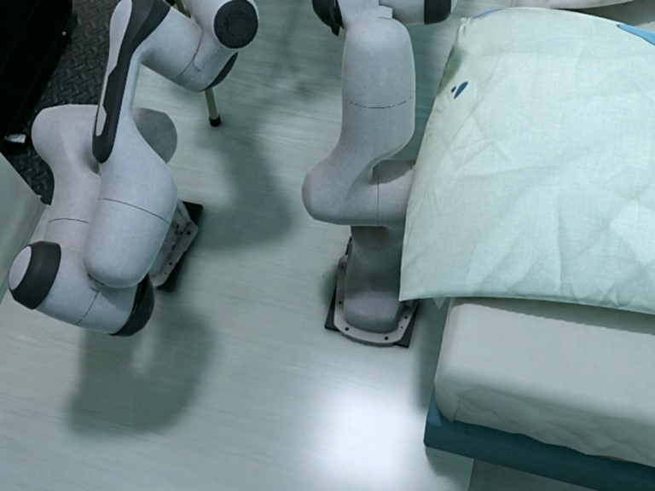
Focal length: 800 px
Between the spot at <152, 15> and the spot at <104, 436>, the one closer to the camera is the spot at <152, 15>.
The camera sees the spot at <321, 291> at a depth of 63.9 inches.
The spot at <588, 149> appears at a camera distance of 41.5 inches.
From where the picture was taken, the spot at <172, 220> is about 63.9 inches away.
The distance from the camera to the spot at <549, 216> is 41.2 inches.
